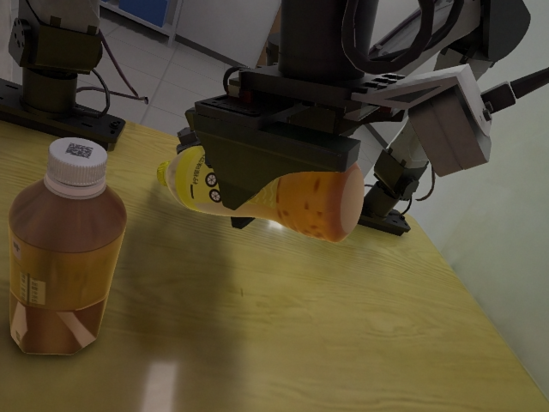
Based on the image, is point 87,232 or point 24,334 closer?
point 87,232

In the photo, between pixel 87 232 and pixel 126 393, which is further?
pixel 126 393

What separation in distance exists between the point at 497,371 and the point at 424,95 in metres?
0.55

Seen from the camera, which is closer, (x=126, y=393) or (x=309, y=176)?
(x=309, y=176)

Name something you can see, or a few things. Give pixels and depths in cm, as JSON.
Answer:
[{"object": "white bottle cap", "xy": [82, 156], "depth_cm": 17.1}, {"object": "tea bottle", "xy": [49, 231], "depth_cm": 17.3}]

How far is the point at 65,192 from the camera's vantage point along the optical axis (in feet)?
0.57

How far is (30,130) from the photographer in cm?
43.7

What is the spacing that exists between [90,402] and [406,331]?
0.41m

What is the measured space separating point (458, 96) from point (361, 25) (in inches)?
2.61

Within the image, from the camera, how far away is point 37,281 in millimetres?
191

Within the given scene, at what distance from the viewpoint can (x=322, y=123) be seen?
0.27 m

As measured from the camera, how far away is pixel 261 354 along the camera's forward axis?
332mm

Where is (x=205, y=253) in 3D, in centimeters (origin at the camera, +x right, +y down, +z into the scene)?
(-9.2, 6.4, 40.6)

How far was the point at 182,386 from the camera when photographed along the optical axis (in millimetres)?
275

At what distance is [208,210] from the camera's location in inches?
11.33

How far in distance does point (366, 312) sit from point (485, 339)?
0.26m

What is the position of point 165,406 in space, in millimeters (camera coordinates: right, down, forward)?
(-93, 171, 258)

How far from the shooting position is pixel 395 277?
564mm
